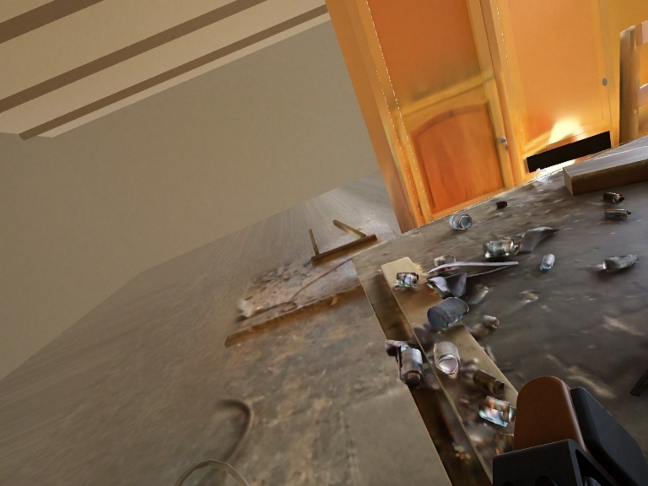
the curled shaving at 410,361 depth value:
25.6 cm
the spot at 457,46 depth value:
132.5 cm
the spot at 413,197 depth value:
150.2 cm
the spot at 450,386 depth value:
22.7 cm
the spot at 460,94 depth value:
138.5 cm
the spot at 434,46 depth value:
132.2 cm
